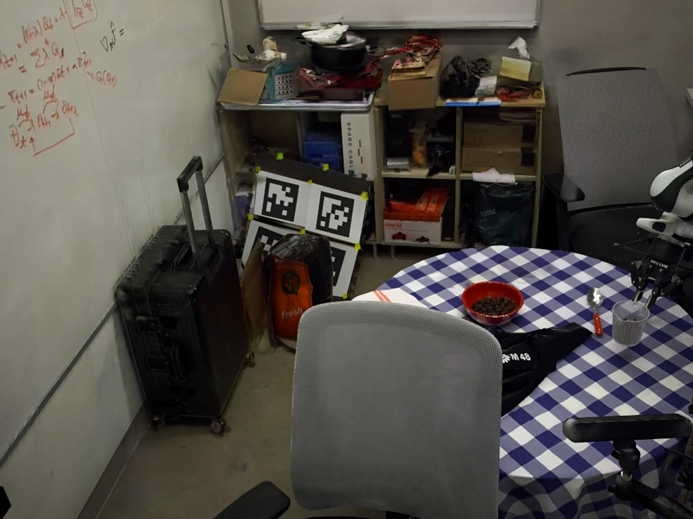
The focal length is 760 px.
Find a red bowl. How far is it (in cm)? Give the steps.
Pixel: (473, 292)
Edge pixels: (462, 303), (523, 303)
Apparent size = 523 - 462 = 61 px
Physical size ≈ 16.0 cm
Distance from the camera = focal length * physical size / apparent size = 760 * 16.0 / 61 = 199.3 cm
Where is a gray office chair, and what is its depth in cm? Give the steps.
Pixel: (413, 420)
Edge pixels: (291, 406), (500, 413)
Apparent size = sqrt((500 - 291)^2 + (413 - 406)^2) = 209 px
Physical size ≈ 44.6 cm
Distance from the camera = focal length * physical size / apparent size = 760 * 44.6 / 209 = 162.2 cm
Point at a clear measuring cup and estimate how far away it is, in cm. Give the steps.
Pixel: (635, 310)
Edge pixels: (630, 346), (631, 301)
Apparent size = sqrt((631 - 630)^2 + (346 - 301)^2) = 45 px
Physical size ≈ 11.0 cm
Distance from the camera = focal length * physical size / apparent size = 760 * 11.0 / 45 = 185.8 cm
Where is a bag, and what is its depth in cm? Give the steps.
Pixel: (309, 256)
Edge pixels: (267, 294), (332, 291)
Apparent size = sqrt((332 - 267)^2 + (294 - 291)^2) = 65 px
Physical size ≈ 27.1 cm
Distance from the camera = focal length * physical size / apparent size = 760 * 27.1 / 65 = 316.9 cm
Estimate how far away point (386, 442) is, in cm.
164.6
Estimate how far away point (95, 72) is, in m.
2.320
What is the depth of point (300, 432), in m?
1.656
